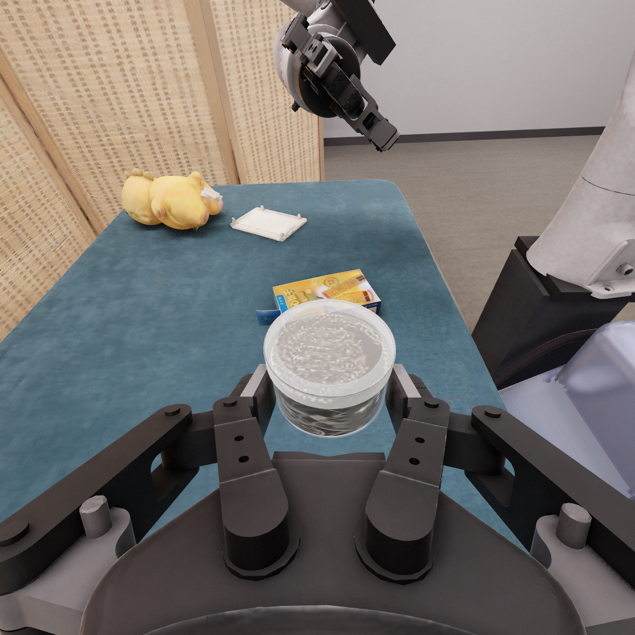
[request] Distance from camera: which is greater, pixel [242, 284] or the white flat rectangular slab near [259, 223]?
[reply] the white flat rectangular slab near [259, 223]
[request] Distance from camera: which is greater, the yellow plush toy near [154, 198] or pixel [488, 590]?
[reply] the yellow plush toy near [154, 198]
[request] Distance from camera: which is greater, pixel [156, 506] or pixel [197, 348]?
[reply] pixel [197, 348]
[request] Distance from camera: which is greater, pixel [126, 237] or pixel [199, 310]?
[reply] pixel [126, 237]
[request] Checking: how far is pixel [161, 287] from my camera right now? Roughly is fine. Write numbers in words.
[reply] fifty-six centimetres
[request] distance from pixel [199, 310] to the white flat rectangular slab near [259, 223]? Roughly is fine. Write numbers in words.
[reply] twenty-eight centimetres
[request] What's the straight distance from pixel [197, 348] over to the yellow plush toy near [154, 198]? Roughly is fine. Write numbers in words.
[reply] thirty-eight centimetres
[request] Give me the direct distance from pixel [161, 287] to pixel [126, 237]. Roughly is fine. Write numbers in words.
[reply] twenty-three centimetres
